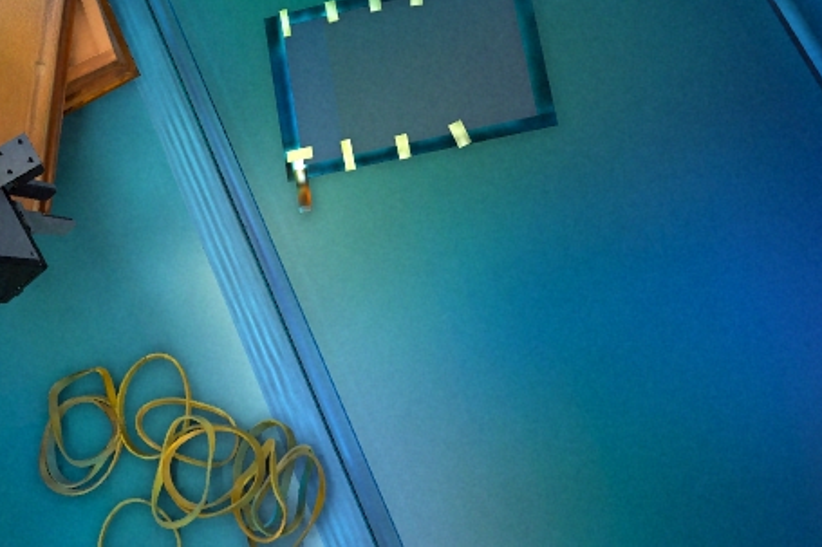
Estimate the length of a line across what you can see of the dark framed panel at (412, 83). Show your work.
Real span ≈ 21.6 cm
Edge pixels: (278, 114), (543, 54)
Span in the image = √((543 − 278)² + (114 − 54)²) = 272 px
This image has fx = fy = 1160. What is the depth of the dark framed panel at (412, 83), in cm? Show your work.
Depth = focal length × real span / span in the image = 1160 × 21.6 / 272 = 92.1 cm
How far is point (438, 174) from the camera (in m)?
0.91
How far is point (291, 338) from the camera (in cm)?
91.2
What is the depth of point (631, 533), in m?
0.82
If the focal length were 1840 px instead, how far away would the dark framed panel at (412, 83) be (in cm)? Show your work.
Depth = focal length × real span / span in the image = 1840 × 21.6 / 272 = 146.1 cm
